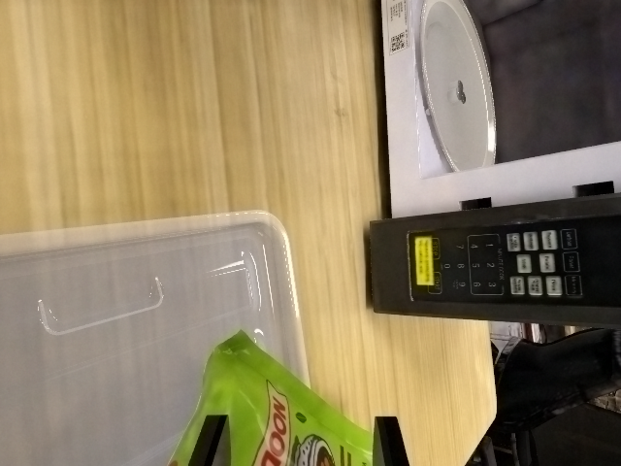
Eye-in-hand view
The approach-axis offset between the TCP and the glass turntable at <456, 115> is 14.1 in.
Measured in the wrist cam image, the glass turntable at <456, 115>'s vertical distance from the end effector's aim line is 5.4 in up.
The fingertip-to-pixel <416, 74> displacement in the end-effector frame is 4.2 in right, 6.6 in up and 10.6 in forward.
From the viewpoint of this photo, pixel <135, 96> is 8.0 in away.
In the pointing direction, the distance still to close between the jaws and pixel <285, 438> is 1.8 in.
